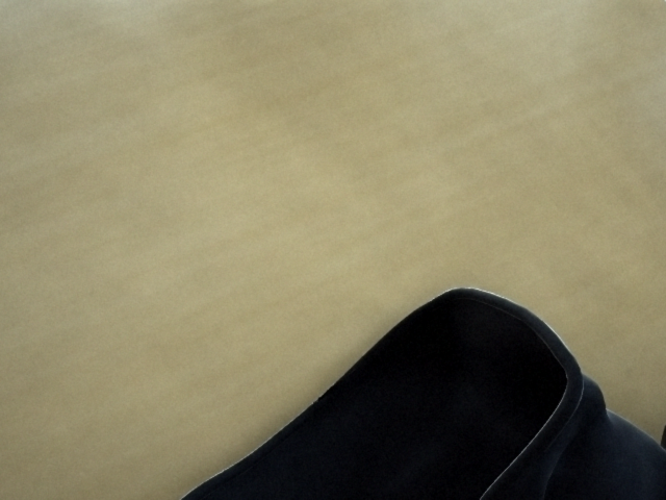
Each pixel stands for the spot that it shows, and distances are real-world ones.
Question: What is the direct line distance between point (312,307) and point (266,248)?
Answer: 3.7 cm

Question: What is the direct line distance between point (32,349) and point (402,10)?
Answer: 27.2 cm

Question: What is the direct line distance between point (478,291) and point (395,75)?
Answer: 17.3 cm

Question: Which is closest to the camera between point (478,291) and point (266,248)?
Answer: point (478,291)

